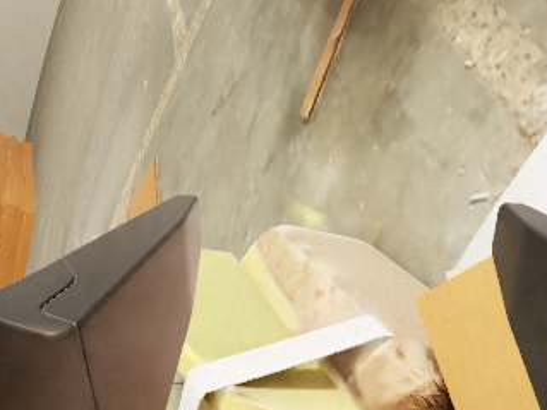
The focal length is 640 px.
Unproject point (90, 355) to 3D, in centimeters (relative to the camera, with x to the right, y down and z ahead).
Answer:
(-1.9, 1.6, 6.3)

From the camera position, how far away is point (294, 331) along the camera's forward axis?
0.394 m

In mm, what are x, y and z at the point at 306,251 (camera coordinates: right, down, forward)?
(22, 32, 440)

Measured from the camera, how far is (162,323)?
0.286 ft

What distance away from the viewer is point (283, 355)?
0.332 meters

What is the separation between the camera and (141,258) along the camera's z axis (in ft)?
0.258

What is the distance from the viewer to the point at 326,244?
0.468 m

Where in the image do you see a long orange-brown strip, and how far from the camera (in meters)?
(328, 60), 0.629 meters

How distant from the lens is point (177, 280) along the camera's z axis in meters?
0.093

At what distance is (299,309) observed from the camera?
0.401 meters

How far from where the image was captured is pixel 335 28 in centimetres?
62.8
